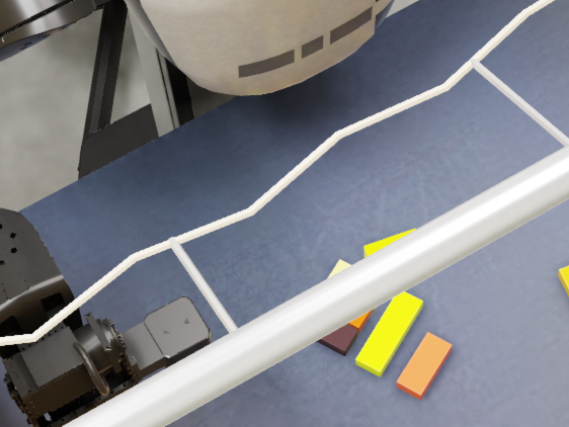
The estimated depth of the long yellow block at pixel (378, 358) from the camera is 1.71 m.
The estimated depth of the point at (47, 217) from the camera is 1.82 m.
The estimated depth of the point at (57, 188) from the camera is 2.69 m.
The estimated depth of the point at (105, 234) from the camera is 1.81 m.
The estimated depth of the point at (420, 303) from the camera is 1.73 m.
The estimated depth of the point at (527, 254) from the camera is 1.77 m.
